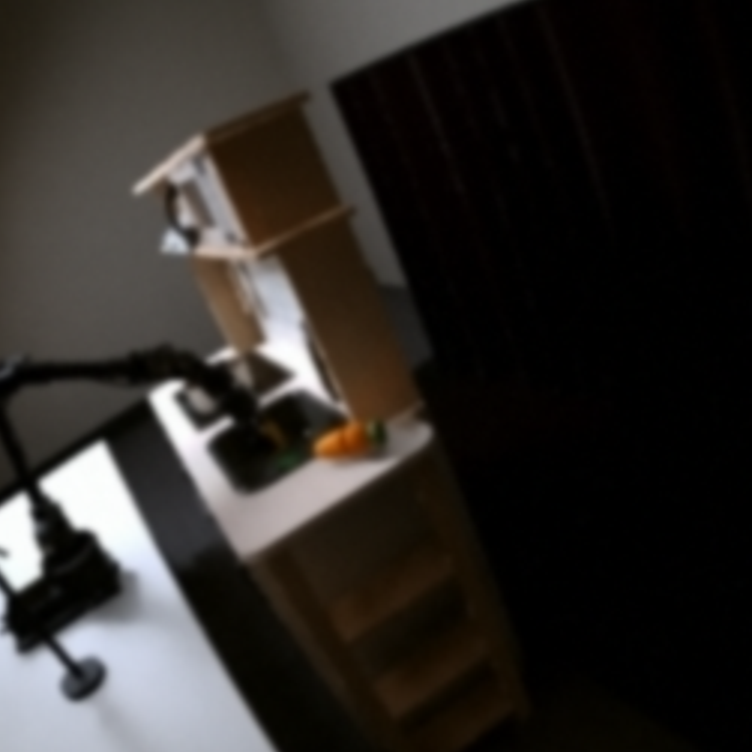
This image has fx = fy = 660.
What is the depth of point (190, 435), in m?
1.052
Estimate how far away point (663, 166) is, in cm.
116.8
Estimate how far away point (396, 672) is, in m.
0.937
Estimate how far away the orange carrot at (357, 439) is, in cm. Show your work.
Actual span ≈ 8.9 cm
Endpoints: (315, 450), (386, 432)
Apparent span = √((386 - 315)² + (450 - 432)²) = 73 px
Distance from the camera = focal length · actual span / apparent span = 660 · 8.9 / 73 = 80.5 cm
